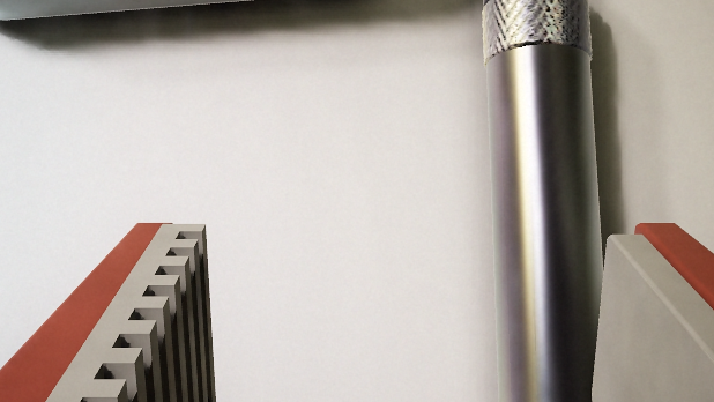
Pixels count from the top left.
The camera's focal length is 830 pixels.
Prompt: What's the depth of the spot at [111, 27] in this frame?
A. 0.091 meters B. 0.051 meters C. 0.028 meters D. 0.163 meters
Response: D

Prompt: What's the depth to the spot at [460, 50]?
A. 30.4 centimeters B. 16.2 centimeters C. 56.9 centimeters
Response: B

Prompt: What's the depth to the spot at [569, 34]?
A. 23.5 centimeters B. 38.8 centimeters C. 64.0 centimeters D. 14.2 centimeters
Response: D

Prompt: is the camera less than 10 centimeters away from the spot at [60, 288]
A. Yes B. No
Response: B

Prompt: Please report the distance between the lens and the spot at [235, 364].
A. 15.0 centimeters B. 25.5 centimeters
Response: A

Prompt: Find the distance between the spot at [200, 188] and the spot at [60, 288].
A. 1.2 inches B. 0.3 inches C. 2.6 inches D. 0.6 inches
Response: A

